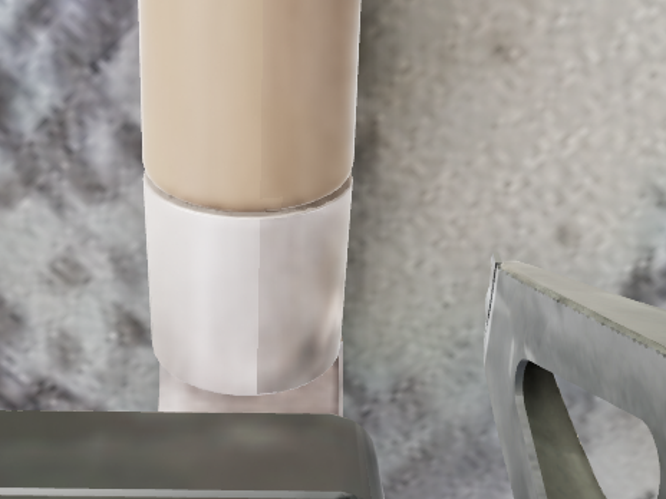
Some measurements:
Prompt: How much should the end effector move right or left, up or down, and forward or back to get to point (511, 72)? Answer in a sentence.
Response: That's 4.6 cm to the right, 2.6 cm up and 3.1 cm forward.

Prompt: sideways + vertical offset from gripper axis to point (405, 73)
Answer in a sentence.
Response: Go 2.8 cm to the right and 2.5 cm up.

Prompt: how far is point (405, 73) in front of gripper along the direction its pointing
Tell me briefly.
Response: About 3.1 cm.

